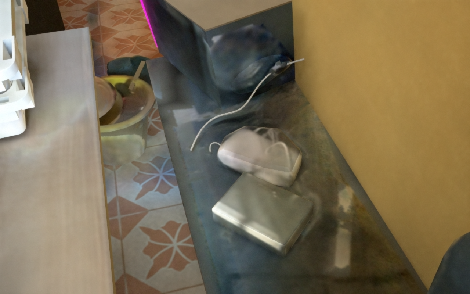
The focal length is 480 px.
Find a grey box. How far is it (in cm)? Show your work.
Position in the image: (264, 224)
Endpoints: (226, 192), (301, 232)
Size in pixels = √((301 − 226)² + (232 − 192)²) = 85 px
Physical size ≈ 17.0 cm
Depth = focal length × physical size ÷ size in pixels = 480 × 17.0 ÷ 85 = 96.0 cm
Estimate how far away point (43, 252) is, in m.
0.513
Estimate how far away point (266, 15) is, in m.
1.117
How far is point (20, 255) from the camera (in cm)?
51.1
